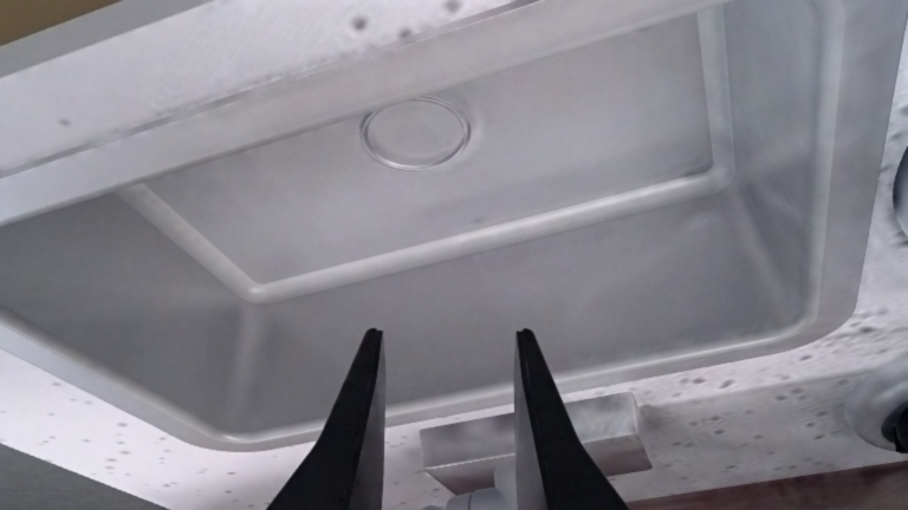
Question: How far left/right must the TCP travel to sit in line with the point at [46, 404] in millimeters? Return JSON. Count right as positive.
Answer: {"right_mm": -153}

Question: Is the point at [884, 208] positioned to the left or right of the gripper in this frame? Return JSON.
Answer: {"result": "right"}

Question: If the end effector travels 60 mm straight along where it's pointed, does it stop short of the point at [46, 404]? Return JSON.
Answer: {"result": true}

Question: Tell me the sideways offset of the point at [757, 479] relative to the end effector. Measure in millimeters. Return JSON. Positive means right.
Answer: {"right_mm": 168}

